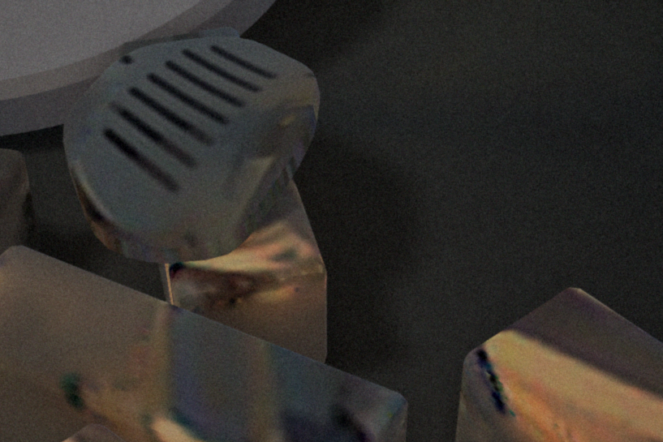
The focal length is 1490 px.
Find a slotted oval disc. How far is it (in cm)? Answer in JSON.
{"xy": [220, 104], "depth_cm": 32.5}
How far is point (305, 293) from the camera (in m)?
0.291
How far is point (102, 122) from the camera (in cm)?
32.1
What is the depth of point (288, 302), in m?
0.292
